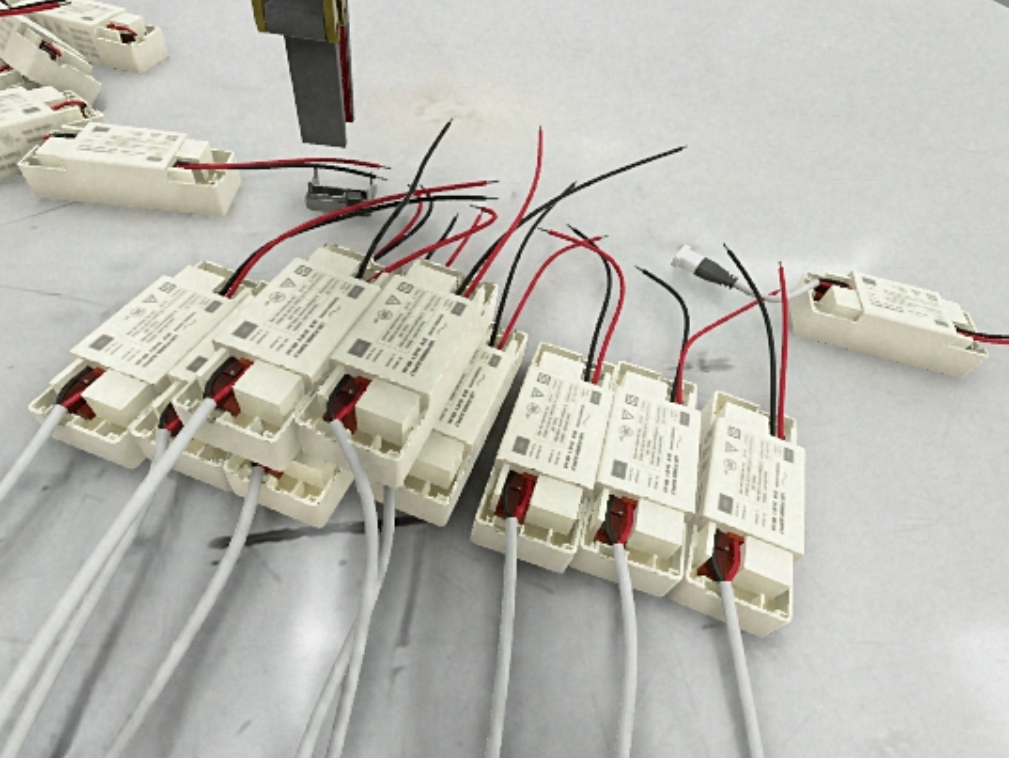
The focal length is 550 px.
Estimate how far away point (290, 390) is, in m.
0.19
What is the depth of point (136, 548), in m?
0.20
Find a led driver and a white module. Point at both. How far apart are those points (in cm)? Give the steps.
Led driver: at (756, 465), depth ≈ 22.9 cm
White module: at (164, 185), depth ≈ 30.6 cm
Difference in the image plane ≈ 33.1 cm
Depth difference = 30.6 - 22.9 = 7.7 cm
Distance = √(difference in the image plane² + depth difference²) = √(33.1² + 7.7²) = 34.0 cm
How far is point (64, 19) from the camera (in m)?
0.39
